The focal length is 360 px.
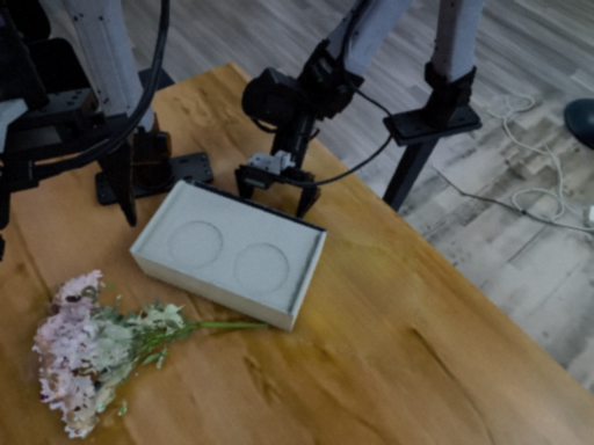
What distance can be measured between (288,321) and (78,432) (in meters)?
0.280

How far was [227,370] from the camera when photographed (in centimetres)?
50.9

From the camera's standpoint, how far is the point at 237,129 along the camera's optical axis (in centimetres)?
75.2

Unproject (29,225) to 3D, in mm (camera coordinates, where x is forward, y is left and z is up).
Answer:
(602, 441, -5)

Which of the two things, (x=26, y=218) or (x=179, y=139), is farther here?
(x=179, y=139)

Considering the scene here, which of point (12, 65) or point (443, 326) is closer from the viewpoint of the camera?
point (12, 65)

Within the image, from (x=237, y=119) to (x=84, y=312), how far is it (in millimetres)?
471

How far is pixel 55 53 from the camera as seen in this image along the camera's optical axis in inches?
41.46

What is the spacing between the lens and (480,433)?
19.34 inches

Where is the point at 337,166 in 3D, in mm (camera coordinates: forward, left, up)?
(720, -79, 111)

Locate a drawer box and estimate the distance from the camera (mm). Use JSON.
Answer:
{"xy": [233, 260], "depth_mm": 518}

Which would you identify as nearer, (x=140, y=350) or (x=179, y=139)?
(x=140, y=350)

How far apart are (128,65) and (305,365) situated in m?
0.466

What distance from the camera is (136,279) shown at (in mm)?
567

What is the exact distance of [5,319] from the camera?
0.522 m

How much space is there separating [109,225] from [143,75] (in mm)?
545

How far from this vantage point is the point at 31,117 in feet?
0.686

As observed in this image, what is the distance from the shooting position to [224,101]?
0.792 meters
